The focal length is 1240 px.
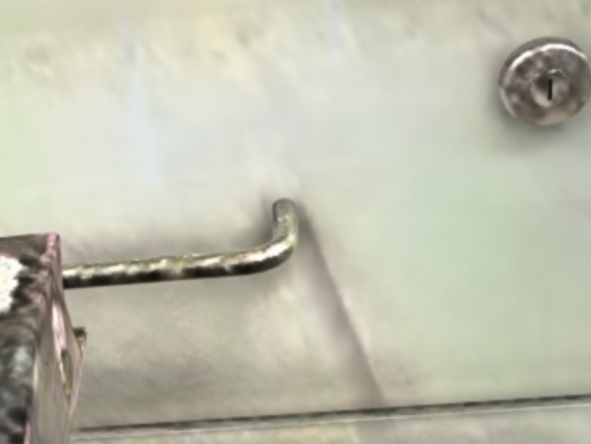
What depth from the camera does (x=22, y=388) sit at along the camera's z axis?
0.181 meters

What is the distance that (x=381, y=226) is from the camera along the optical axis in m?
0.358

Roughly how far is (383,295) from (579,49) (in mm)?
91

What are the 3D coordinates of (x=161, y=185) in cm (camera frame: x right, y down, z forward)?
(-3.8, -1.0, 34.8)

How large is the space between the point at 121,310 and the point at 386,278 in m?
0.079

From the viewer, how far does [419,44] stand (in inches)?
12.99

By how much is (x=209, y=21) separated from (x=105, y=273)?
0.072 meters

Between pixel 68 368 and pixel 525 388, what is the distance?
215mm

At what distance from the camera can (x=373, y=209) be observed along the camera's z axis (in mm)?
355

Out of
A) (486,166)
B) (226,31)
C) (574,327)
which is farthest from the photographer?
(574,327)

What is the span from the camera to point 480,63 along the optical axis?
1.094 feet

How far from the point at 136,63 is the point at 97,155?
1.18 inches

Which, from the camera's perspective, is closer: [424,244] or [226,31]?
[226,31]

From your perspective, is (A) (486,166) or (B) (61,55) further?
(A) (486,166)

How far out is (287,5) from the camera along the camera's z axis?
0.323 meters

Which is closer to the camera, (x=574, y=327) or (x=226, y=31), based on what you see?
(x=226, y=31)

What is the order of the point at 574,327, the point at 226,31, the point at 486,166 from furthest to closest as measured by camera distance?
the point at 574,327
the point at 486,166
the point at 226,31

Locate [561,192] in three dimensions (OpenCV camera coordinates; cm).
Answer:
(7.3, -0.8, 35.5)

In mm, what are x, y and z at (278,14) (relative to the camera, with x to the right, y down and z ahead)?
(-4, -54, 324)

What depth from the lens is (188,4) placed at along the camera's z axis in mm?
321

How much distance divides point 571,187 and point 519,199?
0.014 m

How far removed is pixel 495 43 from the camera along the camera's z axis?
0.331 m

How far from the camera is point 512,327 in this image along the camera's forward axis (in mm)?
378
